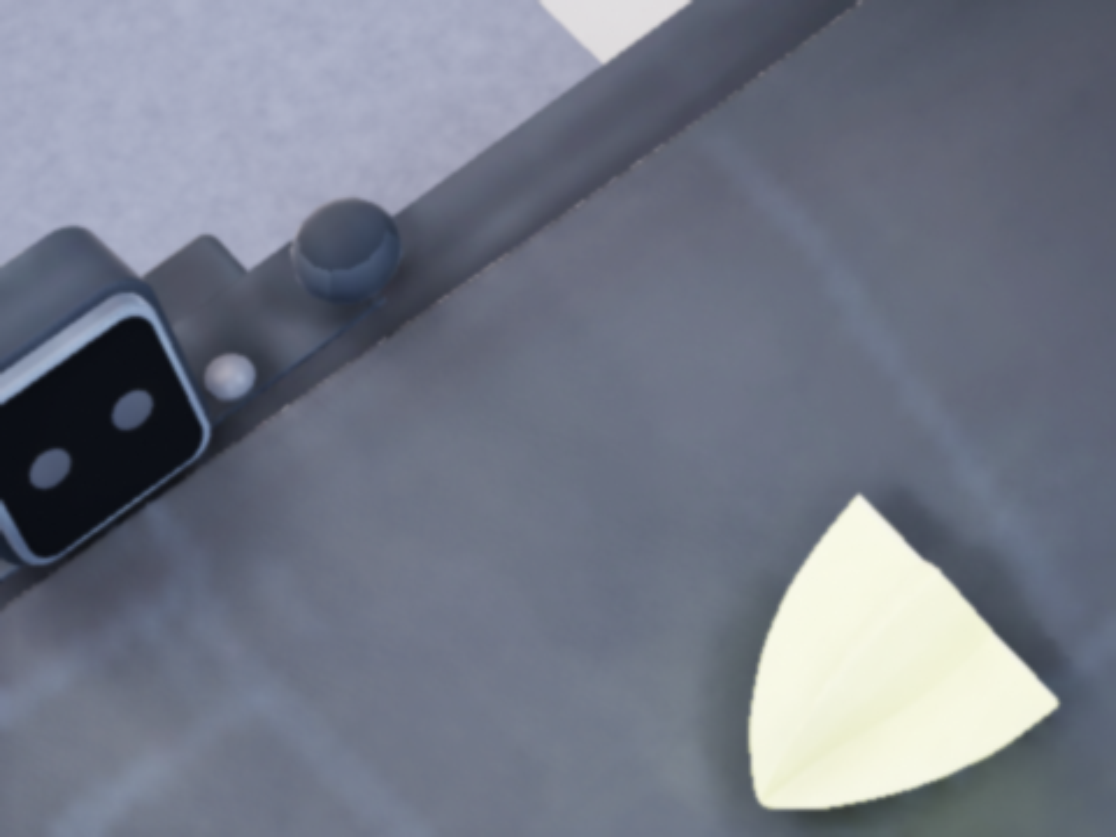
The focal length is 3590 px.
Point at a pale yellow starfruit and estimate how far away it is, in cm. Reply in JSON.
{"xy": [856, 721], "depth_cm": 61.0}
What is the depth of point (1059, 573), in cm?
65.2
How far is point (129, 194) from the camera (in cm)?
159.9
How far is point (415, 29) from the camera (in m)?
1.64
